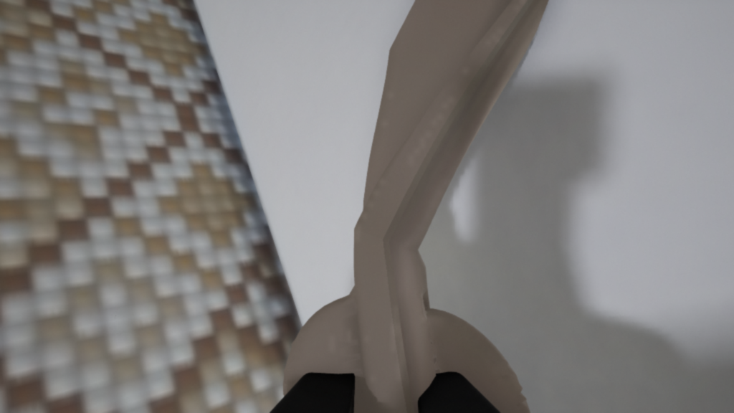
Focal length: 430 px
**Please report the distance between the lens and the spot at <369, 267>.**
Roughly 7 cm.

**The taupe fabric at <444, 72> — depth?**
It's about 11 cm away.

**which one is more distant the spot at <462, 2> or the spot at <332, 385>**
The spot at <462, 2> sits farther back.

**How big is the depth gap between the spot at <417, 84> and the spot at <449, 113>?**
3 cm, approximately.

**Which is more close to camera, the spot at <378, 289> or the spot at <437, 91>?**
I'd say the spot at <378, 289>.

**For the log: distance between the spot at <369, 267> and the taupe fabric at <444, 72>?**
They're about 6 cm apart.

